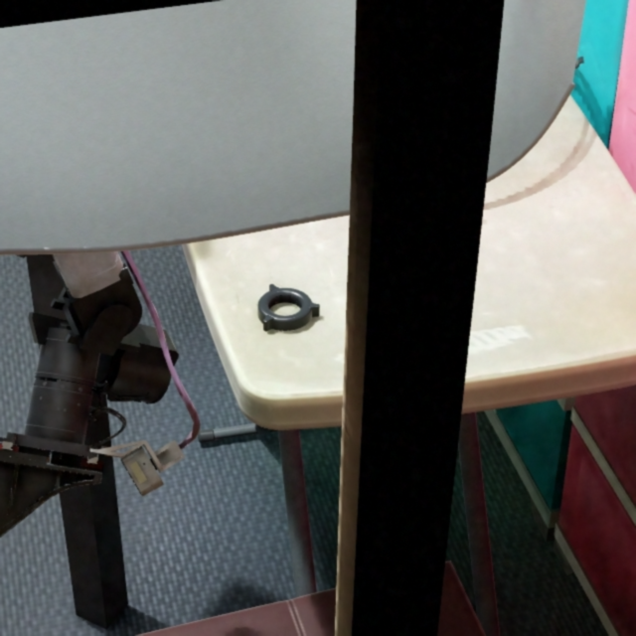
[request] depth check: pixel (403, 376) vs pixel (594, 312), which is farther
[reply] Pixel (594, 312).
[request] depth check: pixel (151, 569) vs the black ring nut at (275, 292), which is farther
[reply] Pixel (151, 569).
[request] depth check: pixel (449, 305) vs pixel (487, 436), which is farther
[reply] Pixel (487, 436).
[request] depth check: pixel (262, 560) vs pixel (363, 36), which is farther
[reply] Pixel (262, 560).
